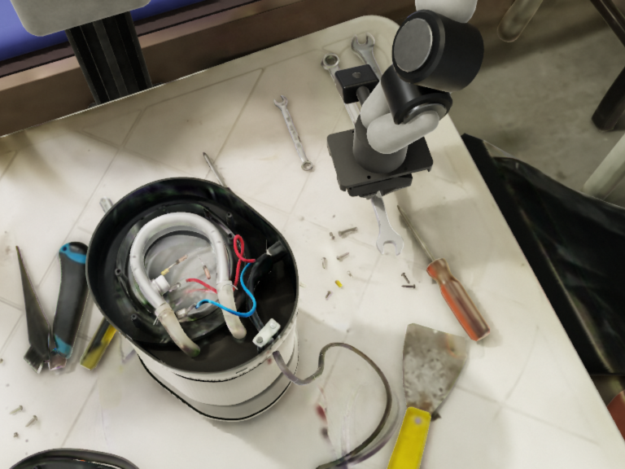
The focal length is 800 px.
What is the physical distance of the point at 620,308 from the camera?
1.585 m

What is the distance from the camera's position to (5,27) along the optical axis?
4.645 ft

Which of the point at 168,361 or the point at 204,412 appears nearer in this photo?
the point at 168,361

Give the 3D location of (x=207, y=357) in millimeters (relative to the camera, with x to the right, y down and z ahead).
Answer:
(-95, 111, 724)

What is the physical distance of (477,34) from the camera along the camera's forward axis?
711 mm

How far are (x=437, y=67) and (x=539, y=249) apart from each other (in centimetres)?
102.4

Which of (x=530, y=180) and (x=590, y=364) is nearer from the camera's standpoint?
(x=590, y=364)

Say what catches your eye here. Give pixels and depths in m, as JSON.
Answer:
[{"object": "red screwdriver", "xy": [479, 327], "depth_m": 0.918}, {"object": "small yellow handled screwdriver", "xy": [85, 361], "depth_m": 0.906}, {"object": "yellow putty knife", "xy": [428, 387], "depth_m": 0.909}, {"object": "silver wrench", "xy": [384, 238], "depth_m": 0.924}]

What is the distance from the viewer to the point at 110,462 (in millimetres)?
849

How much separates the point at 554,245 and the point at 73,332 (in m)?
1.053

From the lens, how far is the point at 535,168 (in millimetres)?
1732

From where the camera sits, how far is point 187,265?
2.447ft

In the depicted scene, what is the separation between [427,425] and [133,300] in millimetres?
362

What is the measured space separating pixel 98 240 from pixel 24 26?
39.1 cm

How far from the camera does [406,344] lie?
929 millimetres

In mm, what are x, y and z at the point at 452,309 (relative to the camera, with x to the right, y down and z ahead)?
(162, 87, 939)

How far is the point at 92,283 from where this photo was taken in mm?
720

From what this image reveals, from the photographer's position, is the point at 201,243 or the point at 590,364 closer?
the point at 201,243
